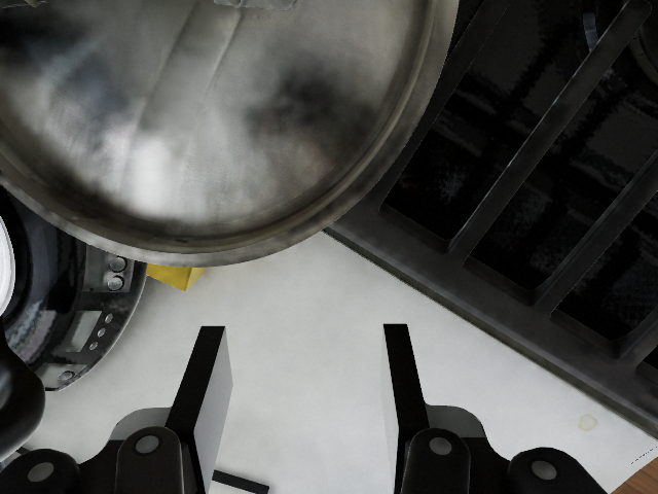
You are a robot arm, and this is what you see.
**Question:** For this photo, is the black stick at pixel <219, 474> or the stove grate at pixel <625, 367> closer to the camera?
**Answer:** the stove grate

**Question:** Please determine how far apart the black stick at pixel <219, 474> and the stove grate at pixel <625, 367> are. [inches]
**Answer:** about 11.1 inches

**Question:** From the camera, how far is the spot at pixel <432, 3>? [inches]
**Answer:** about 6.0 inches

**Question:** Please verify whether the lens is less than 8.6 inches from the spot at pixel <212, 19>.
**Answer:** yes

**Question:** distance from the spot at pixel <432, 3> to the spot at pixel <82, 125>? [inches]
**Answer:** about 4.9 inches

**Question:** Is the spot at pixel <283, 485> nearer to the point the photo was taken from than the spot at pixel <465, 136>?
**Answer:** no

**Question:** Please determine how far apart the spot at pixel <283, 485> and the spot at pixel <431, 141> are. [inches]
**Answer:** about 10.5 inches

